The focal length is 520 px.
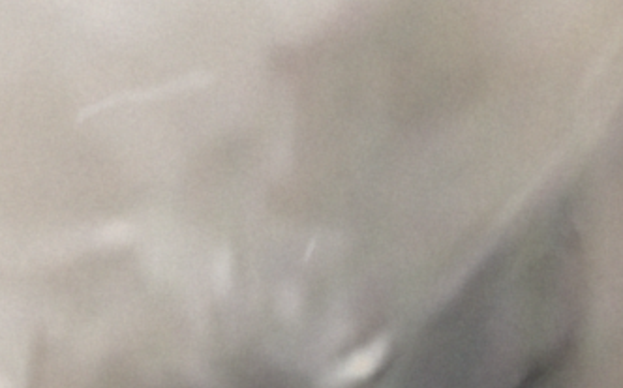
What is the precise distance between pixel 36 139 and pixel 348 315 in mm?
47

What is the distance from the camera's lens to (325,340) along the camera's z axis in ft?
0.209

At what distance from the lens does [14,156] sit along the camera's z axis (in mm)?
73

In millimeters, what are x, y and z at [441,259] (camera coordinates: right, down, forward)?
(16, 8, 64)

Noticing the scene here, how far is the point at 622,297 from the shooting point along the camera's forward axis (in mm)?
72

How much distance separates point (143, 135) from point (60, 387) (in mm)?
38

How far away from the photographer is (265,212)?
0.066 meters

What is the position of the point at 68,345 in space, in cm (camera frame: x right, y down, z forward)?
(-3.5, 2.2, 7.7)

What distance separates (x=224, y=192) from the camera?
0.232ft

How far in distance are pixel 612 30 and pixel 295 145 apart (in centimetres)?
4.6

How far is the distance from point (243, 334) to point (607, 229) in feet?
0.185

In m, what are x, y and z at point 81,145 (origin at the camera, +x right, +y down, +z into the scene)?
(-0.031, -0.006, 0.071)

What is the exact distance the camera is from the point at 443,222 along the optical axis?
0.206 feet

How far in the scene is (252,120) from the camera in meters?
0.070

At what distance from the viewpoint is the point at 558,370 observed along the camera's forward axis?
0.071 meters

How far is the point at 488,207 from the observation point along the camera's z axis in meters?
0.064

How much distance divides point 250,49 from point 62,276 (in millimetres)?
42

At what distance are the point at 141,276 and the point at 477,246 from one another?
4.6 centimetres
